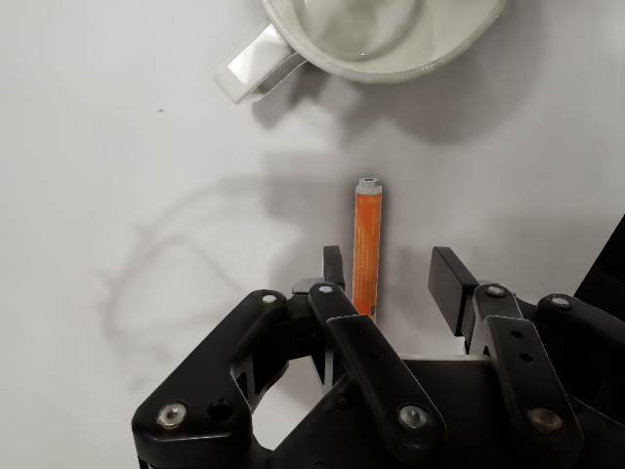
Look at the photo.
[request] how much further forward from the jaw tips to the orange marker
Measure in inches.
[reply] 2.5 inches
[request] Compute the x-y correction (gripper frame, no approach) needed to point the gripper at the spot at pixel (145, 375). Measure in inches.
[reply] 6.4 inches left; 5.2 inches down
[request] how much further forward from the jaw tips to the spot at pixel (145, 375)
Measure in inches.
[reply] 2.9 inches
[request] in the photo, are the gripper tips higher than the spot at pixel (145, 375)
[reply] yes
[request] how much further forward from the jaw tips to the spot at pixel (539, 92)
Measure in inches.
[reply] 3.2 inches
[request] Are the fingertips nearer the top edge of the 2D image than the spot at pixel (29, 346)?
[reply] yes
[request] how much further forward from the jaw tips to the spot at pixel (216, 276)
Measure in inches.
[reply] 3.0 inches
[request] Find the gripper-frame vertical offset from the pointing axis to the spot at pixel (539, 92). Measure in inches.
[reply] 2.9 inches up
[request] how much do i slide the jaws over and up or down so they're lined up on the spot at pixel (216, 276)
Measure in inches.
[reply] 3.9 inches left; 1.8 inches down
